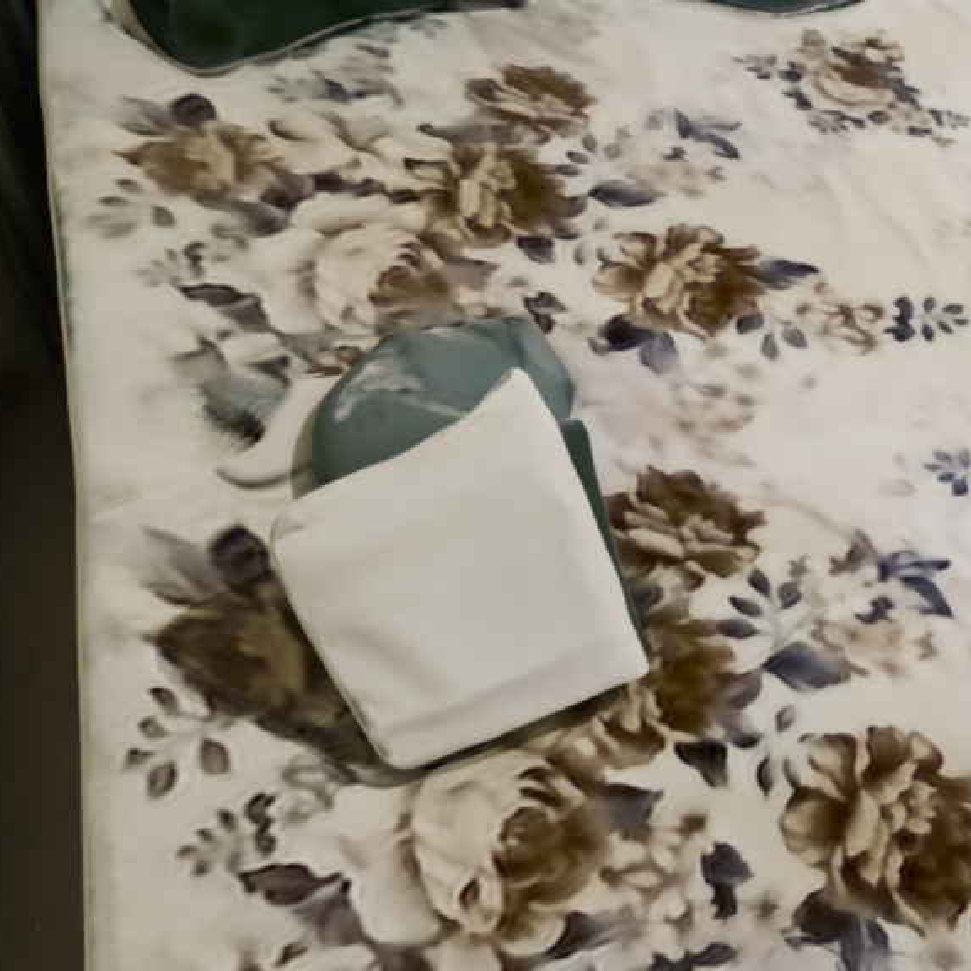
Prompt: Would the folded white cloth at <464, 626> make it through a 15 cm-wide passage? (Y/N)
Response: N

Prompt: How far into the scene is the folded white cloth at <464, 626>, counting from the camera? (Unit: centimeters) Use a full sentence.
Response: From where the picture was taken, the folded white cloth at <464, 626> is about 96.9 cm away.

